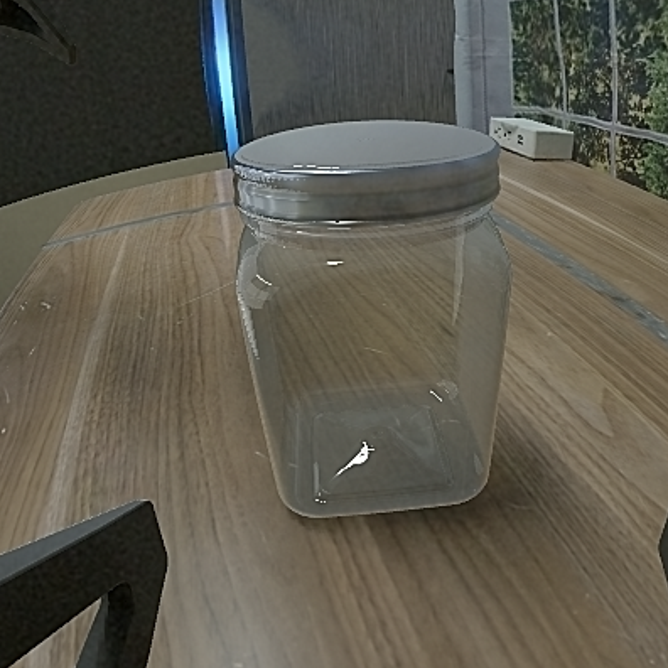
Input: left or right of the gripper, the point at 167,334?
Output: left
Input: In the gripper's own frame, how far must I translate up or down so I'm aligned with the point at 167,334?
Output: 4.4 cm down
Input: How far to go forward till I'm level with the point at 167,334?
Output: about 24.5 cm
